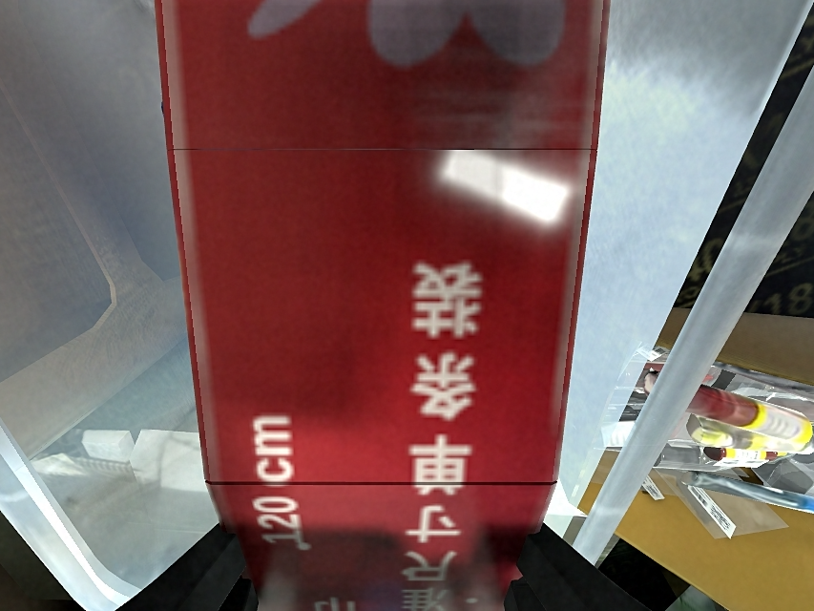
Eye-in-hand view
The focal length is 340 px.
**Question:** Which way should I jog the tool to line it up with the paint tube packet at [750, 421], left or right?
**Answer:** right

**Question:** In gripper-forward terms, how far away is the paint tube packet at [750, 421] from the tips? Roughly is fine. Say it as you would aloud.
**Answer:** twenty centimetres

